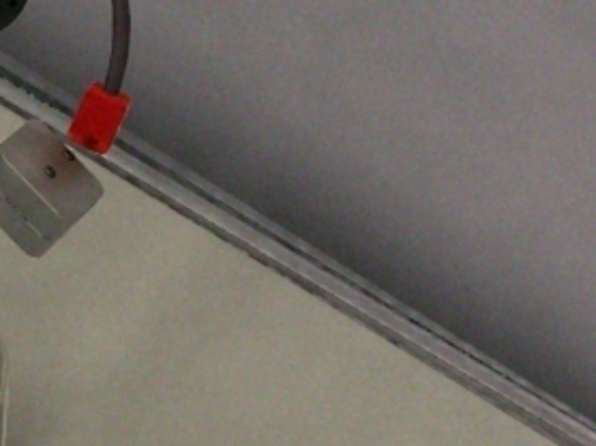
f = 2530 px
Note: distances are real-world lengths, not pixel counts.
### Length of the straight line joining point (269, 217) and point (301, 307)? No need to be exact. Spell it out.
Ten centimetres.

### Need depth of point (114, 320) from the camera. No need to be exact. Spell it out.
One hundred thirty-five centimetres.

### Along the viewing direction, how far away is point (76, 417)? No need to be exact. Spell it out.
One hundred thirty-one centimetres.

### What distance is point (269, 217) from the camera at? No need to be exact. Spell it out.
One hundred forty-five centimetres.

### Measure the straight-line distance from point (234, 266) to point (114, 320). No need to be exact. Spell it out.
Seven centimetres.

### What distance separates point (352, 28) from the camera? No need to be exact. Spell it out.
One hundred twenty-eight centimetres.

